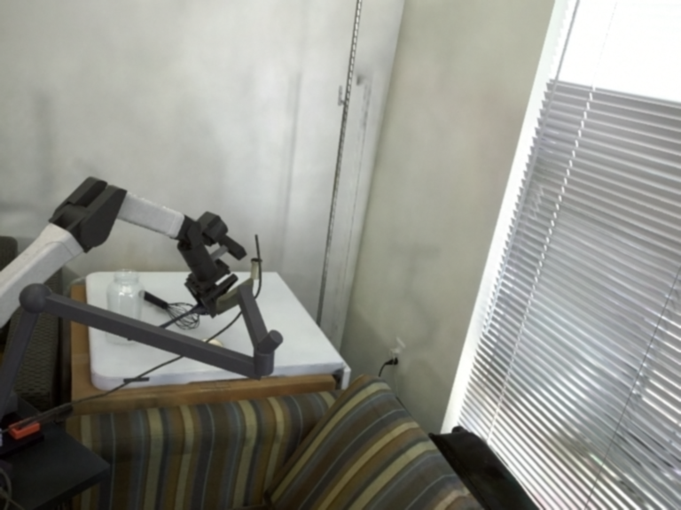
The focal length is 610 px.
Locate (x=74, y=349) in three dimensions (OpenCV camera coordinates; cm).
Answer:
(-65.7, 23.3, 151.0)

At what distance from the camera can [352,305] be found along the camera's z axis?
8.078 feet

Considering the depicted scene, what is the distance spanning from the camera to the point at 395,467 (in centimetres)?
117.2

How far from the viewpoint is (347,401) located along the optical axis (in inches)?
53.40

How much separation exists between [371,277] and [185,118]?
877 mm

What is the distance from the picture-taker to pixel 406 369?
6.764 ft

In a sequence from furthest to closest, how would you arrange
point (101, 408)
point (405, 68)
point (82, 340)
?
1. point (405, 68)
2. point (82, 340)
3. point (101, 408)

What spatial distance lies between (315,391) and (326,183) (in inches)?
36.87

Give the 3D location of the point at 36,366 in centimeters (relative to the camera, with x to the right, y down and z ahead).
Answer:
(-71.9, 26.4, 144.9)

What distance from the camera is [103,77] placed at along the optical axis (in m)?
1.86

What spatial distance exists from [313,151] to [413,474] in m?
1.33

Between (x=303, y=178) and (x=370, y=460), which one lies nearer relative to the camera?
(x=370, y=460)

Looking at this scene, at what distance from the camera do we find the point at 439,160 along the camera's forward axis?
190.4 centimetres

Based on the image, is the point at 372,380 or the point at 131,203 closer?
the point at 131,203

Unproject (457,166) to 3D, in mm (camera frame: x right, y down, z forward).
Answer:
(348, -264, 1813)

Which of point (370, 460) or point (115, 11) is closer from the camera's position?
point (370, 460)

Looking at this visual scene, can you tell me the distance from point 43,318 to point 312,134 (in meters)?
1.06

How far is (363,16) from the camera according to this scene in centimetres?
208.6

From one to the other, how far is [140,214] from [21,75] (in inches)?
34.40

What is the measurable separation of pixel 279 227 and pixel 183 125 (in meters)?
0.50

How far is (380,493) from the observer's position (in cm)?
114.9

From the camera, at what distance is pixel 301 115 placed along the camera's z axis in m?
2.13

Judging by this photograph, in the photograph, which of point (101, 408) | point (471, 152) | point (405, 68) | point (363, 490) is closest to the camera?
point (363, 490)
